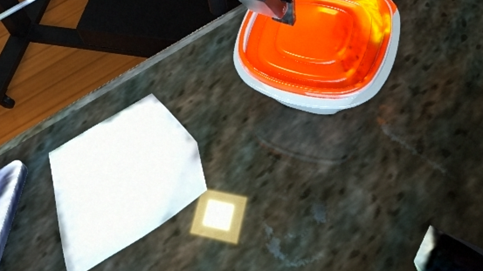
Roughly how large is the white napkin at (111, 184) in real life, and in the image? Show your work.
Physical span ≈ 18.5 cm
Opposite edges: (57, 218), (191, 135)
Apparent span = √((191 − 57)² + (218 − 135)²) = 158 px
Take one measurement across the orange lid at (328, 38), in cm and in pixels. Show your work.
Physical span ≈ 15.5 cm
Opposite edges: (245, 18), (385, 53)
Apparent span = √((385 − 245)² + (53 − 18)²) = 144 px
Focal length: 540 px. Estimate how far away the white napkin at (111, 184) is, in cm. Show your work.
Depth = focal length × physical span / apparent span = 540 × 18.5 / 158 = 63.2 cm
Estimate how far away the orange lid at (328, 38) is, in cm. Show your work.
Depth = focal length × physical span / apparent span = 540 × 15.5 / 144 = 58.1 cm
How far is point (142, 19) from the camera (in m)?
1.714
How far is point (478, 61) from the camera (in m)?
0.638
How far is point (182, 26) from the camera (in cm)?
167.1
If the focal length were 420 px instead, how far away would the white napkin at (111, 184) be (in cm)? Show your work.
Depth = focal length × physical span / apparent span = 420 × 18.5 / 158 = 49.2 cm
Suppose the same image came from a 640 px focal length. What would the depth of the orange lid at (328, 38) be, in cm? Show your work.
Depth = focal length × physical span / apparent span = 640 × 15.5 / 144 = 68.9 cm
